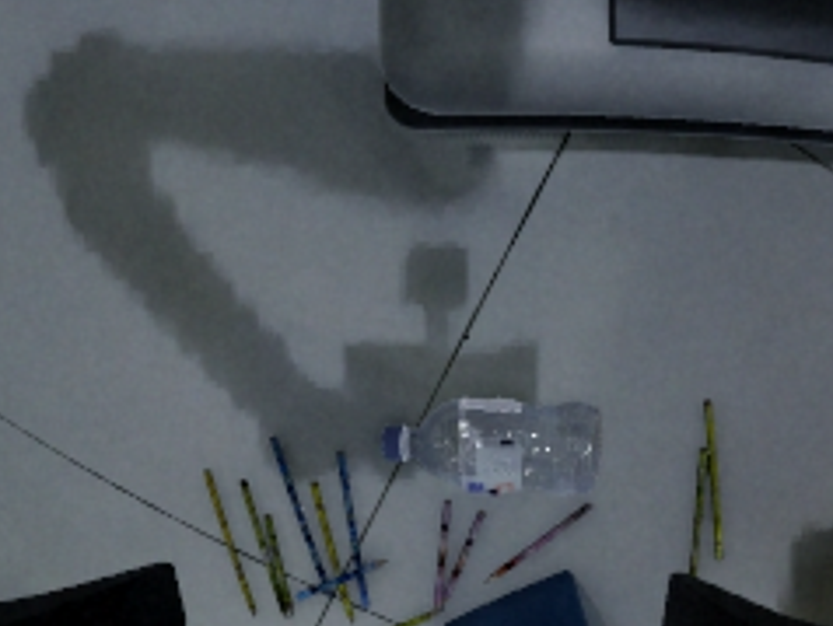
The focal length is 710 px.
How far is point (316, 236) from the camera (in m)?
0.599
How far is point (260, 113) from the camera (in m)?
0.571
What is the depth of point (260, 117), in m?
0.572
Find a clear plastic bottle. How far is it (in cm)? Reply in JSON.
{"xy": [498, 442], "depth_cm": 58.9}
